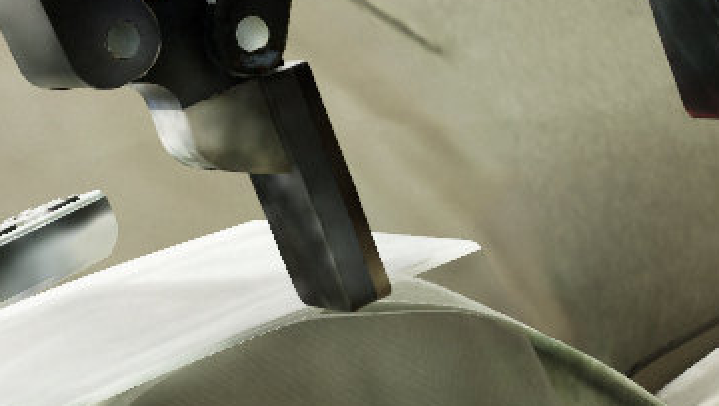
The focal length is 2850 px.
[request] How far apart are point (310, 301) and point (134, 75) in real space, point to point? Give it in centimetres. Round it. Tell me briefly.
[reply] 5 cm
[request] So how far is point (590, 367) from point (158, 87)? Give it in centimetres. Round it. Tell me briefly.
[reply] Roughly 44 cm in a straight line.
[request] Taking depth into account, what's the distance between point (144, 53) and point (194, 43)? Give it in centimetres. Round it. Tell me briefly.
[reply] Roughly 1 cm.
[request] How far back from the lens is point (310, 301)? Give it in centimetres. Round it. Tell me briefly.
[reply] It's 43 cm away.
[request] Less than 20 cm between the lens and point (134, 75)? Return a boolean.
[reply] False
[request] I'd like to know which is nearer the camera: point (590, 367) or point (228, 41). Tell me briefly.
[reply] Point (228, 41), by the look of it.
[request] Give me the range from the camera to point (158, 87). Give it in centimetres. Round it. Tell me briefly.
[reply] Depth: 41 cm.
